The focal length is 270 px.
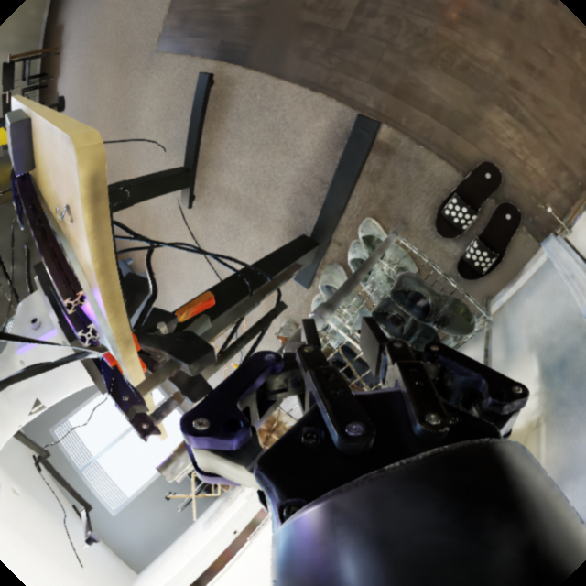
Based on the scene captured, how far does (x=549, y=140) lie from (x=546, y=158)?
0.188 feet

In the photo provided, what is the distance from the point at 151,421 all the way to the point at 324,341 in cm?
103.3

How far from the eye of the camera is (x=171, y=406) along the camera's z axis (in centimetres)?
33.1

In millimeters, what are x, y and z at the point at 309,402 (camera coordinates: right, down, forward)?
(6, 43, 102)

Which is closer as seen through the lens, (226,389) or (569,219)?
(226,389)

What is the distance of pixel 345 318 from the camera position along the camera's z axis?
1044 millimetres

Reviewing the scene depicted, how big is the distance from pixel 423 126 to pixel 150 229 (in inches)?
70.61

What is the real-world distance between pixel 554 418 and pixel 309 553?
0.49m

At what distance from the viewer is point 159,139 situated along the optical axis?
126.8 centimetres

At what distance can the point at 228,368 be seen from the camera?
201.4cm

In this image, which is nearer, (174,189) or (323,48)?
(323,48)

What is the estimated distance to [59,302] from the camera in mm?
284

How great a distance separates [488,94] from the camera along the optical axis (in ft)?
1.56

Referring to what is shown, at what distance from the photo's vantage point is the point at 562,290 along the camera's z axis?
0.40m

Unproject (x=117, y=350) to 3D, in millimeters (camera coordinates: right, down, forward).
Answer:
(-199, 65, 262)

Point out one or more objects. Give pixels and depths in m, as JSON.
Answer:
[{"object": "power brick", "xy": [26, 148], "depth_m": 0.202}, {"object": "dark shoe", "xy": [414, 298], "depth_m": 0.727}, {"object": "wire shoe rack", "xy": [343, 292], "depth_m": 0.462}, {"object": "slide sandal", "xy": [452, 217], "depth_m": 0.672}]

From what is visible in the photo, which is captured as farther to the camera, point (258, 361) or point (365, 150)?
point (365, 150)

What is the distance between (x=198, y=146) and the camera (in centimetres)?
108.3
